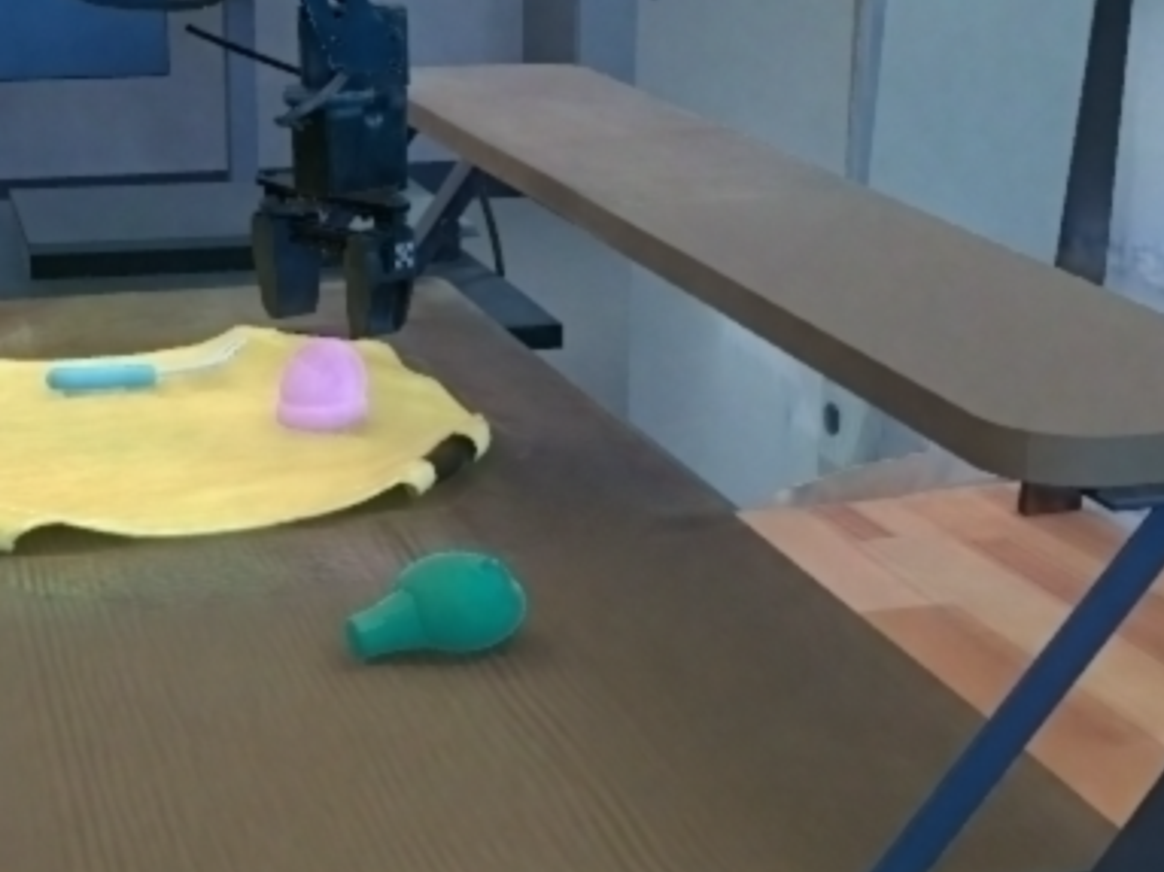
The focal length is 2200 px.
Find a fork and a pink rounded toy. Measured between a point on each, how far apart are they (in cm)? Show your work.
Fork: pixel (53, 381), depth ≈ 107.9 cm
Pink rounded toy: pixel (329, 369), depth ≈ 101.6 cm
Gap across the image ≈ 14.0 cm
Depth gap = 107.9 − 101.6 = 6.3 cm
Total distance = √(gap across the image² + depth gap²) = √(14.0² + 6.3²) = 15.4 cm
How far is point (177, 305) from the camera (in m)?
1.281
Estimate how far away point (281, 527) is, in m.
0.897
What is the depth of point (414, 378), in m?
1.112
